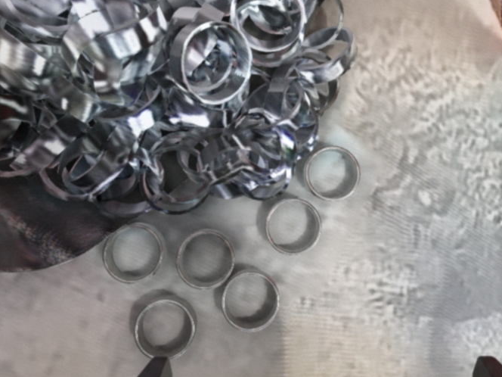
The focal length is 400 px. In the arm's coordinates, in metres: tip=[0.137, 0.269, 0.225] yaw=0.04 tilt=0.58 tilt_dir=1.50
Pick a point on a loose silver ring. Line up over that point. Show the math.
Loose silver ring: at (339, 150)
Spot straight below the gripper: (287, 269)
Error right in the picture ≈ 0.035 m
Error up in the picture ≈ 0.081 m
Picture right, in the arm's axes = (cos(yaw), sin(yaw)) = (cos(0.04), sin(0.04)) = (0.999, 0.040)
Picture up, in the arm's axes = (-sin(yaw), cos(yaw)) = (-0.040, 0.999)
Move = error right × picture right + error up × picture up = 0.035 × (0.999, 0.040) + 0.081 × (-0.040, 0.999) = (0.032, 0.082) m
Target = tip + move = (0.137, 0.269) + (0.032, 0.082) = (0.169, 0.351) m
Distance to move = √(0.032² + 0.082²) = 0.088 m
Already lined up (within 0.02 m)? 0.088 ≥ 0.02, so no
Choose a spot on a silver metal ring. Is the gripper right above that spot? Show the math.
Silver metal ring: at (229, 316)
Spot straight below the gripper: (287, 269)
Error right in the picture ≈ -0.039 m
Error up in the picture ≈ -0.027 m
Picture right, in the arm's axes = (cos(yaw), sin(yaw)) = (cos(0.04), sin(0.04)) = (0.999, 0.040)
Picture up, in the arm's axes = (-sin(yaw), cos(yaw)) = (-0.040, 0.999)
Move = error right × picture right + error up × picture up = -0.039 × (0.999, 0.040) + (-0.027) × (-0.040, 0.999) = (-0.038, -0.029) m
Target = tip + move = (0.137, 0.269) + (-0.038, -0.029) = (0.099, 0.240) m
Distance to move = √((-0.038)² + (-0.029)²) = 0.048 m
Lined up (within 0.02 m)? 0.048 ≥ 0.02, so no
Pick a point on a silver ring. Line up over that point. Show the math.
Silver ring: at (243, 45)
Spot straight below the gripper: (287, 269)
Error right in the picture ≈ -0.029 m
Error up in the picture ≈ 0.133 m
Picture right, in the arm's axes = (cos(yaw), sin(yaw)) = (cos(0.04), sin(0.04)) = (0.999, 0.040)
Picture up, in the arm's axes = (-sin(yaw), cos(yaw)) = (-0.040, 0.999)
Move = error right × picture right + error up × picture up = -0.029 × (0.999, 0.040) + 0.133 × (-0.040, 0.999) = (-0.034, 0.132) m
Target = tip + move = (0.137, 0.269) + (-0.034, 0.132) = (0.103, 0.401) m
Distance to move = √((-0.034)² + 0.132²) = 0.136 m
Already lined up (within 0.02 m)? 0.136 ≥ 0.02, so no
